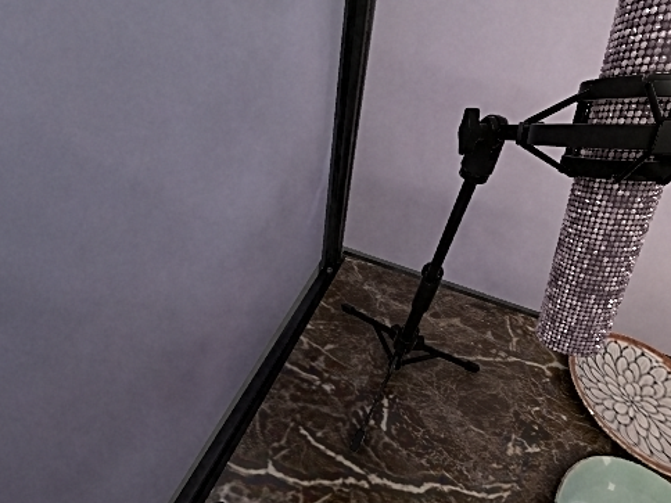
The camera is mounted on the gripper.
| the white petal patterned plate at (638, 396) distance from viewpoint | 38.3 cm |
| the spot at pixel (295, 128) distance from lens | 35.6 cm |
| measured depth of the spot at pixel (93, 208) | 17.2 cm |
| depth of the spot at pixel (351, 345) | 42.4 cm |
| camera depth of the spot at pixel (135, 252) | 20.1 cm |
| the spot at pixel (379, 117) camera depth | 47.4 cm |
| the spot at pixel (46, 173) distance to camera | 15.1 cm |
